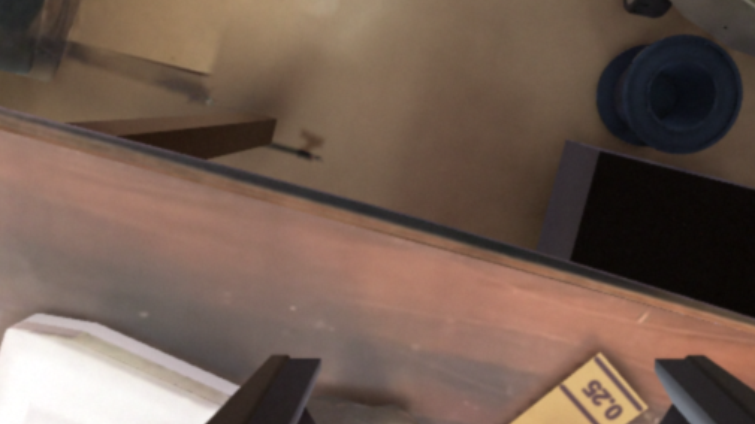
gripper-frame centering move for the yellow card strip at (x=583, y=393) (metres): right by 0.051; down by 0.048
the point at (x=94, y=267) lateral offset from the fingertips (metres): left by 0.158
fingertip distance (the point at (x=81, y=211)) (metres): 0.201
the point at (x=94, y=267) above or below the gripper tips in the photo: above
